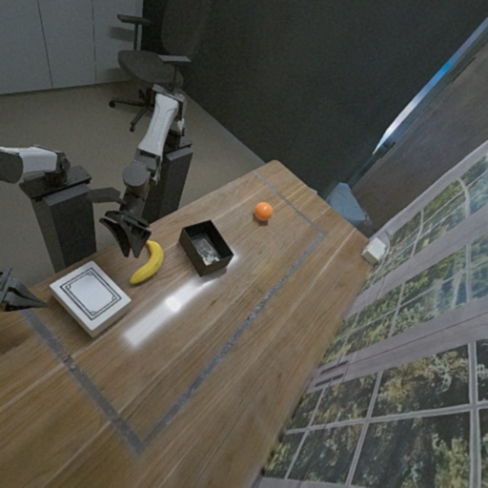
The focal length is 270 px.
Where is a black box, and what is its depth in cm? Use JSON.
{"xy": [202, 230], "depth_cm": 99.1}
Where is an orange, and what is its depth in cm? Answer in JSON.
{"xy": [263, 210], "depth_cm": 111.4}
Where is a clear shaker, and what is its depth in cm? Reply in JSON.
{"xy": [207, 249], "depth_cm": 92.6}
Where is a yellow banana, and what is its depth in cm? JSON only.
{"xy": [136, 277], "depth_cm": 79.7}
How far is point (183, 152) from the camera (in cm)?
123.9
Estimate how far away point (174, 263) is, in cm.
90.2
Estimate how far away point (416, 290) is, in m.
0.730
